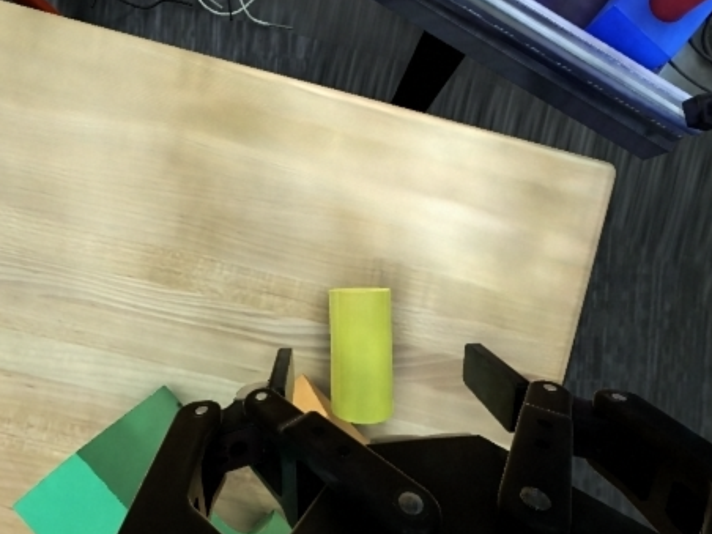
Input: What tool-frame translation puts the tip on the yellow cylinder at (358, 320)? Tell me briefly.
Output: 8 millimeters to the left, 14 millimeters up and 8 millimeters forward, relative to the hand.
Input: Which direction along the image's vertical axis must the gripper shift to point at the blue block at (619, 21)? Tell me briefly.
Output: Up, toward the blue block at (619, 21).
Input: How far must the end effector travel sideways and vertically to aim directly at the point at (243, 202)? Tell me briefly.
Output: Shift it 80 millimeters to the left and 80 millimeters up.
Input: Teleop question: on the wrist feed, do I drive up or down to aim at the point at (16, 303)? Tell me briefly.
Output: The gripper should go up.
